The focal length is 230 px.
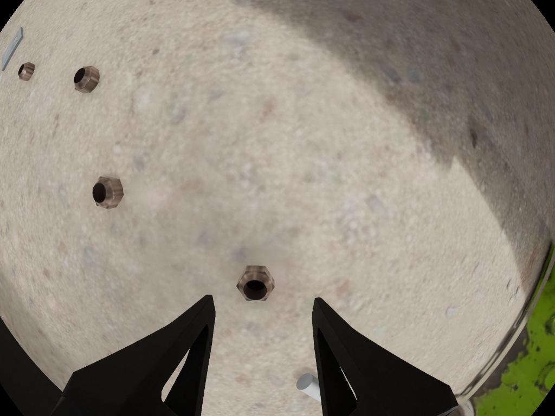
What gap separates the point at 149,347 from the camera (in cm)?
5.0

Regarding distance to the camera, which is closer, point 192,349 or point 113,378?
point 113,378

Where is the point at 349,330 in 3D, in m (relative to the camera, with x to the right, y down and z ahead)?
(0.025, 0.042, 0.067)

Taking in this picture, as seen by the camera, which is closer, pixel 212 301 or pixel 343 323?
pixel 343 323

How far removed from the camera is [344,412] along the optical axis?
0.06 m

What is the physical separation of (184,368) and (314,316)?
0.212 ft

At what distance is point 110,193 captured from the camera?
11.2 cm

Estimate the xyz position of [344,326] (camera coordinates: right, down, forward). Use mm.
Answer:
(24, 42, 71)

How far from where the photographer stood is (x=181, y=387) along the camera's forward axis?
2.66 inches

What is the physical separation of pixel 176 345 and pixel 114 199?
104 millimetres

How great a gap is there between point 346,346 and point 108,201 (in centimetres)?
14.5

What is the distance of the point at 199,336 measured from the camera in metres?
0.09

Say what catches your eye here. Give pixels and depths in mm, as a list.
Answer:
- lug nut [109,197]: 112 mm

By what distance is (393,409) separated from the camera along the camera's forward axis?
30 millimetres

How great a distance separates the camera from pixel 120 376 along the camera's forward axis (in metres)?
0.03

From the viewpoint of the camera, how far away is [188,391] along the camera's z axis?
66 mm

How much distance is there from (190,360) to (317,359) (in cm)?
5.7

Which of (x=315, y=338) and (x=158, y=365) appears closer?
(x=158, y=365)
